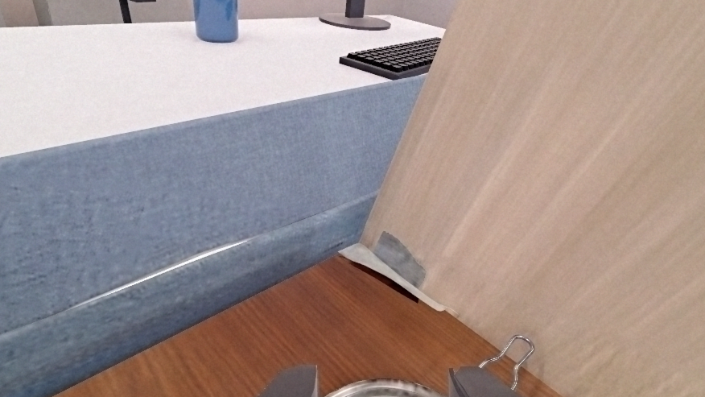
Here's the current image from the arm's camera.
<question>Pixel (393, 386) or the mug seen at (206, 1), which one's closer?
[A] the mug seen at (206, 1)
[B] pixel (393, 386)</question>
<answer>B</answer>
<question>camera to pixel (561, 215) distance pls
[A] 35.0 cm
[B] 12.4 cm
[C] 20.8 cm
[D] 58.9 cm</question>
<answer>C</answer>
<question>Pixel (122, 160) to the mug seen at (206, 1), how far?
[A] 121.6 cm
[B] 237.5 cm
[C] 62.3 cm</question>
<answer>C</answer>
